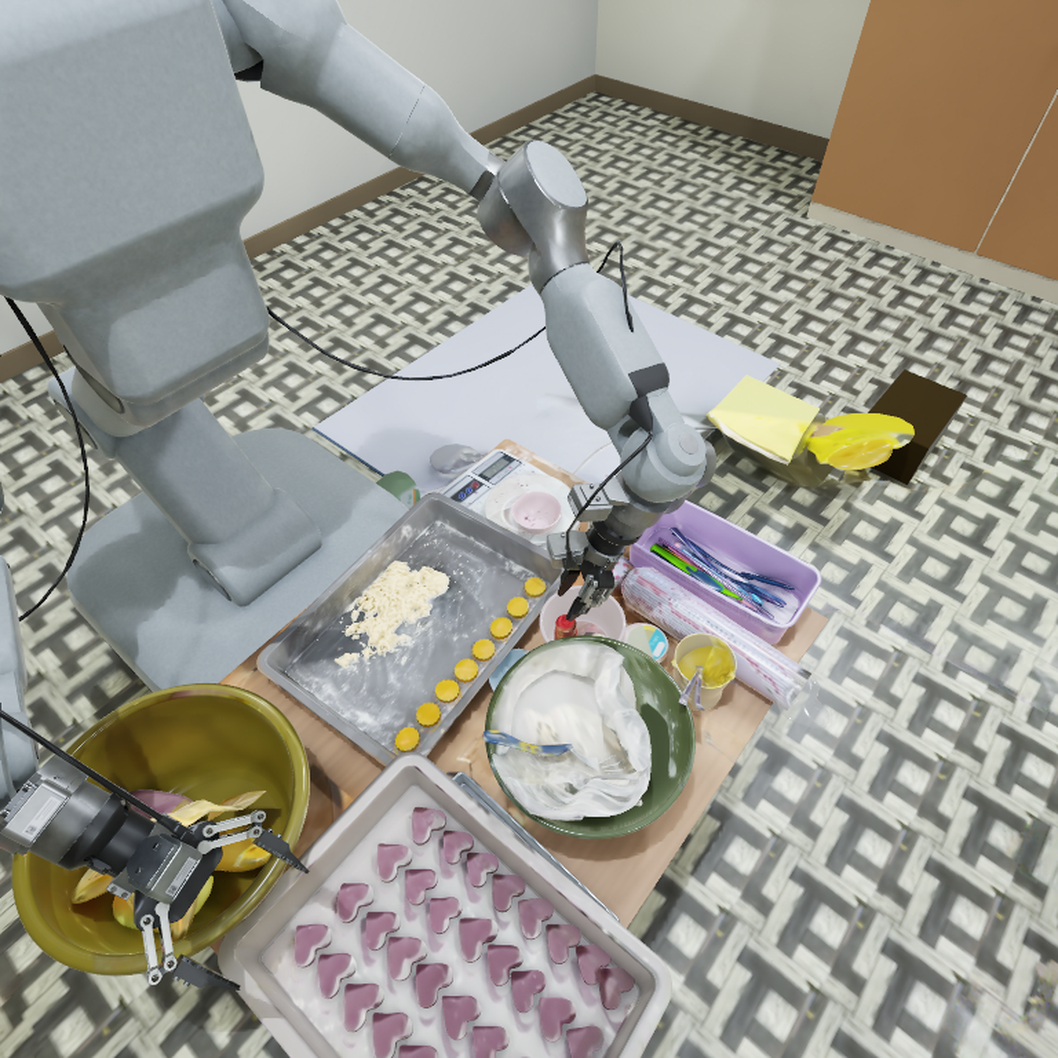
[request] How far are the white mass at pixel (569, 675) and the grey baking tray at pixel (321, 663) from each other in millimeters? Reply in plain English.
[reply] Close to 398 millimetres.
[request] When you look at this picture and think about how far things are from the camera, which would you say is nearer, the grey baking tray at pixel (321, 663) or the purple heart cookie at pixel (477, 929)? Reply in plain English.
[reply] The nearer one is the purple heart cookie.
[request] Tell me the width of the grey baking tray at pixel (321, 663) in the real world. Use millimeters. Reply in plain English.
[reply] I'd put it at 424 millimetres.
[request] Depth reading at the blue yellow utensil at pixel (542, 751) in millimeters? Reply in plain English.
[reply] Its depth is about 892 millimetres.
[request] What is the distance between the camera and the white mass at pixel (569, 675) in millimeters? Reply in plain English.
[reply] It's 967 millimetres away.
